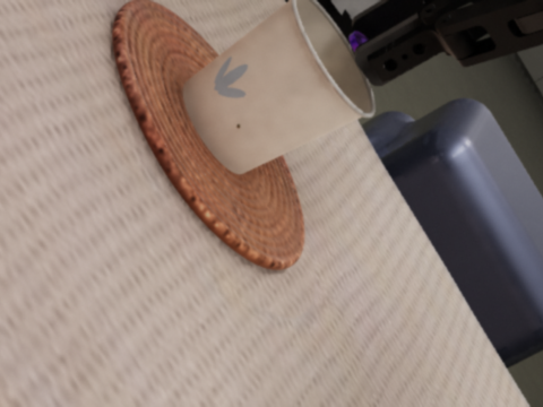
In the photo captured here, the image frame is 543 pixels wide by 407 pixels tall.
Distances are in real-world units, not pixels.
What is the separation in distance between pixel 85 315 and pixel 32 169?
0.06 metres

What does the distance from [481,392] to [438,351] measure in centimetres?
5.7

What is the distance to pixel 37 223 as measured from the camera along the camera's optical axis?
20.78 inches

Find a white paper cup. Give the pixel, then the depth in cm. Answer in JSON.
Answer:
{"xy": [309, 86], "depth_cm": 67.2}

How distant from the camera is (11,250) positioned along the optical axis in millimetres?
501

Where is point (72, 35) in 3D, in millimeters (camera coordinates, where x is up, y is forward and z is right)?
(77, 645, -91)

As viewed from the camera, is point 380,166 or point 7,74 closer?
point 7,74

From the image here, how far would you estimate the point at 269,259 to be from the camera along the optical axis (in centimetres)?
69.5

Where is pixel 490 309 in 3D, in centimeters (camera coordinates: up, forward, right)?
(-8.8, 116.8, 18.1)

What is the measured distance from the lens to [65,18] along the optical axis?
2.122 ft

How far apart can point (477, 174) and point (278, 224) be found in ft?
1.50

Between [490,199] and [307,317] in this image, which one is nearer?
[307,317]

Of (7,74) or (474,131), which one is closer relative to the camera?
(7,74)

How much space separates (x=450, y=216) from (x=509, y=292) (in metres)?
0.08

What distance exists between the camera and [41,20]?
623 mm

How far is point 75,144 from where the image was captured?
0.59m

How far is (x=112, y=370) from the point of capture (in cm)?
52.0

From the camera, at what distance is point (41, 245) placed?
0.52 meters

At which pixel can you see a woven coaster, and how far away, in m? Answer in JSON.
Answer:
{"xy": [145, 36], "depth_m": 0.702}
